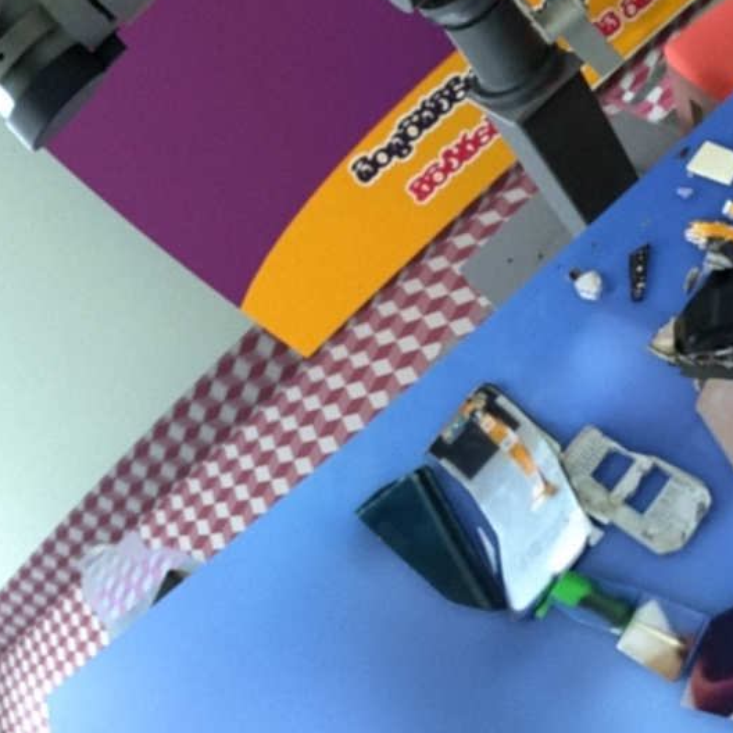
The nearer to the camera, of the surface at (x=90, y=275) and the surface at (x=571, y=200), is the surface at (x=571, y=200).
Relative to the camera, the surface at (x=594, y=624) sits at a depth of 0.4 m.
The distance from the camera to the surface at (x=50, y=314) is 1.6 m.
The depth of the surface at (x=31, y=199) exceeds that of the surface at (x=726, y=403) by 1.0 m.
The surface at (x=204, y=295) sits 1.7 m from the camera.
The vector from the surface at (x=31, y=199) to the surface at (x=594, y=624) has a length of 1.5 m.
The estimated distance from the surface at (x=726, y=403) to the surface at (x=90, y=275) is 1.6 m.
